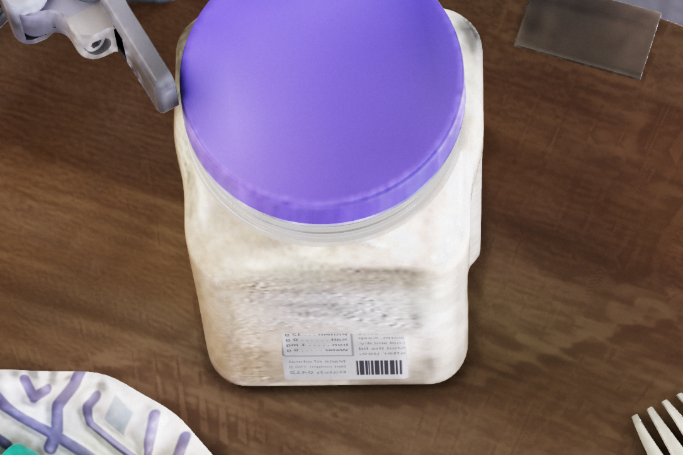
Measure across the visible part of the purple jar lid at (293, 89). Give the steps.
True size: about 9.1 cm
Endpoints: (180, 89), (465, 89)
Size in pixels = 465 - 180 = 285 px
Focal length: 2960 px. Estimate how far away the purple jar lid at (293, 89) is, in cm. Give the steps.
Distance = focal length * true size / size in pixels = 2960 * 9.1 / 285 = 94.5 cm
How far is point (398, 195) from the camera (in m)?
0.93
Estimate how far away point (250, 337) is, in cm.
102.7
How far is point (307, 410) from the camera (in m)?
1.07
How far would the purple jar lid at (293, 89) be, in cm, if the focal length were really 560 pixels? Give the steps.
Distance = focal length * true size / size in pixels = 560 * 9.1 / 285 = 17.9 cm
